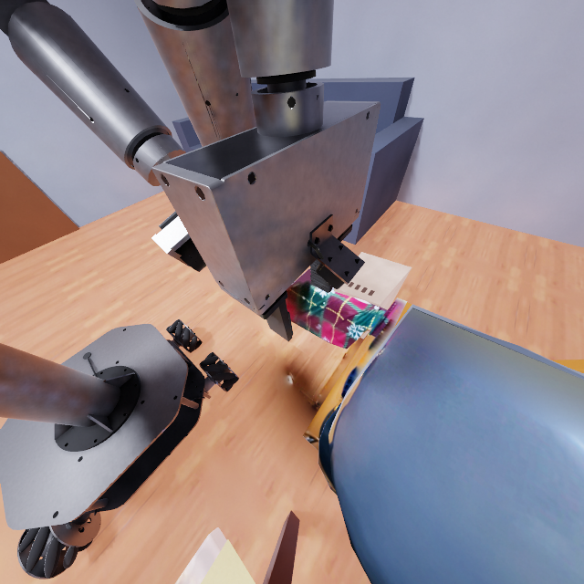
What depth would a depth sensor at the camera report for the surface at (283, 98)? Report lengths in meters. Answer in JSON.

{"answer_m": 0.087}

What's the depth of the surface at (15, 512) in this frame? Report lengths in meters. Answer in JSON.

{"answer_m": 0.516}

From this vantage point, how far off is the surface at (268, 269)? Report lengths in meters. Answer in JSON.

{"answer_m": 0.115}

